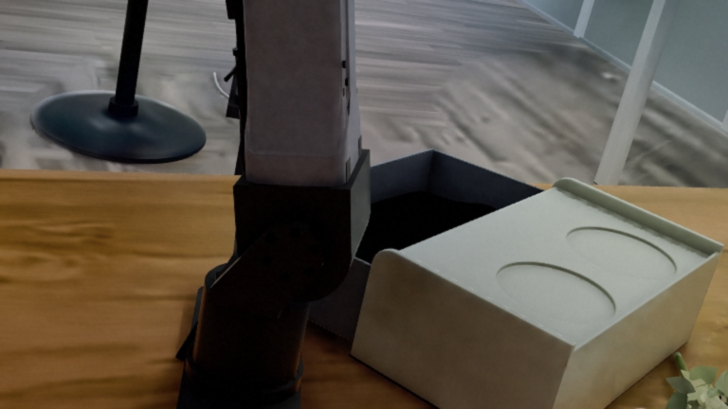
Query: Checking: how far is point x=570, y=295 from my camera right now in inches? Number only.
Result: 27.3
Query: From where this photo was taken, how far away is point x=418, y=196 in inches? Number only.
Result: 35.2
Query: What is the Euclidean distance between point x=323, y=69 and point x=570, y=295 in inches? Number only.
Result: 9.7
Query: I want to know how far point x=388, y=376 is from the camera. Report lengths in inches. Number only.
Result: 27.3
